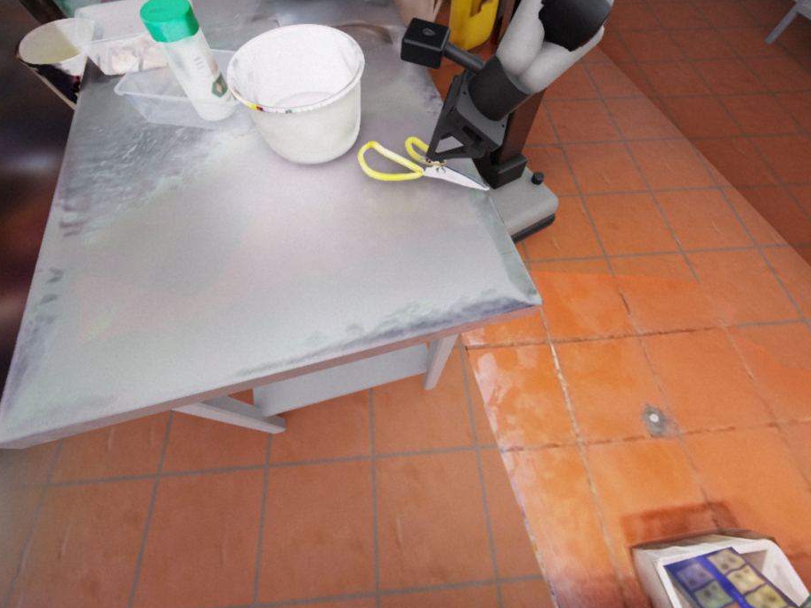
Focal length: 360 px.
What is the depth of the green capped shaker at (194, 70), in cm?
50.2
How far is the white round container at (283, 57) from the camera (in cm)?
51.7
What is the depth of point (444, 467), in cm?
101.3
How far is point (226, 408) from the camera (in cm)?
70.1
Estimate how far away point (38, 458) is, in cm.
101.6
